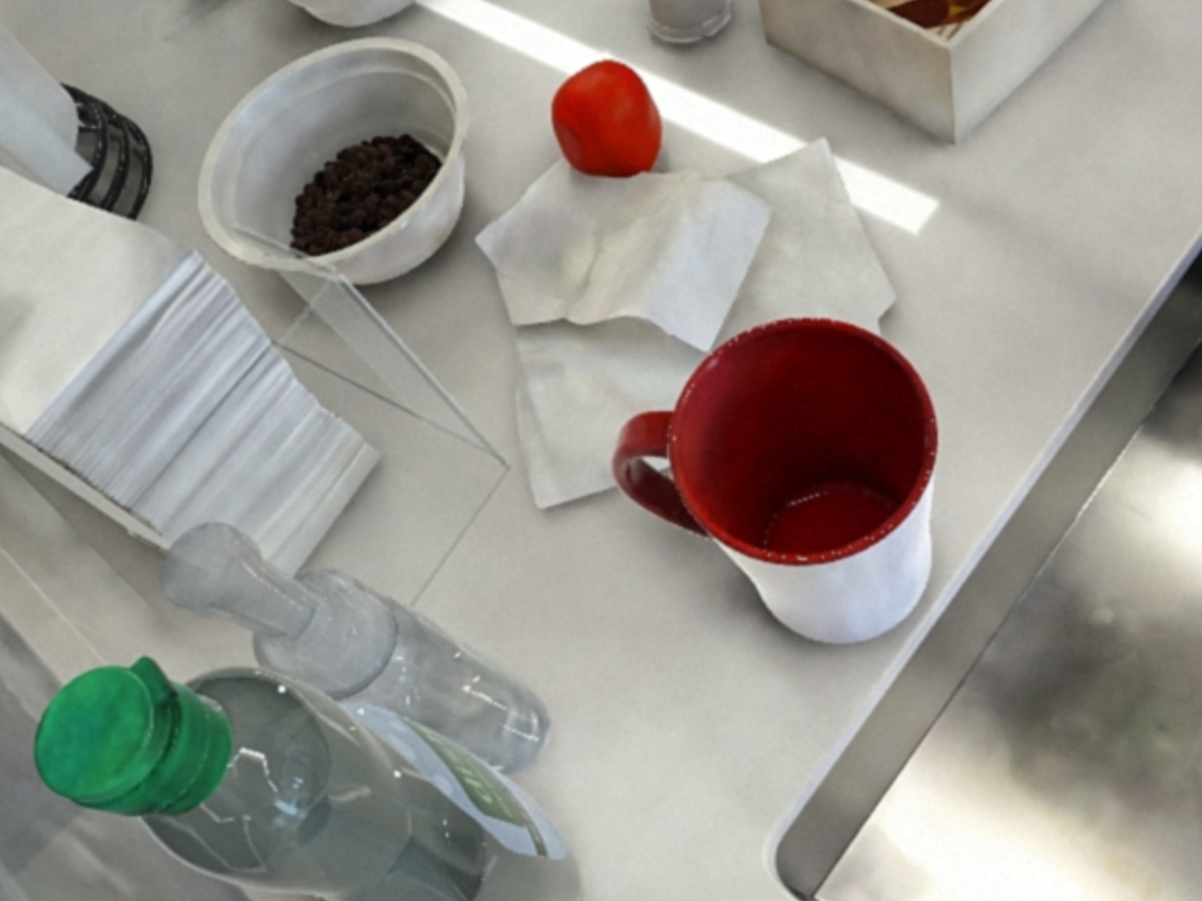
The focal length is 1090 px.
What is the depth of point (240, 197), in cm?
57.4
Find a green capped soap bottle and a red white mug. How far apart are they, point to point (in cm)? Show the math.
Green capped soap bottle: pixel (498, 871), depth ~ 32.8 cm
Red white mug: pixel (802, 501), depth ~ 46.3 cm
Gap across the image ~ 14.7 cm
Depth gap = 46.3 - 32.8 = 13.5 cm
Straight-line distance = sqrt(gap across the image**2 + depth gap**2) = sqrt(14.7**2 + 13.5**2) = 20.0 cm
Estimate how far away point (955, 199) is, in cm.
52.2
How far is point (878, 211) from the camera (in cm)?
52.9
